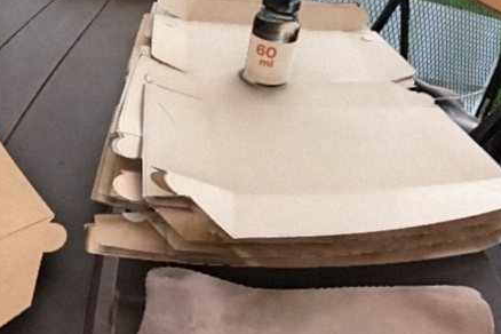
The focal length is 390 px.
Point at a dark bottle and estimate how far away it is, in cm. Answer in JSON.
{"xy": [264, 72], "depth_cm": 32.6}
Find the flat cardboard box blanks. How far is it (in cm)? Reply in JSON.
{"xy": [207, 143], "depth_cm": 24.1}
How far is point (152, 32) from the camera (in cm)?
36.9
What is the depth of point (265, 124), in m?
0.283
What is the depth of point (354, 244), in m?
0.207
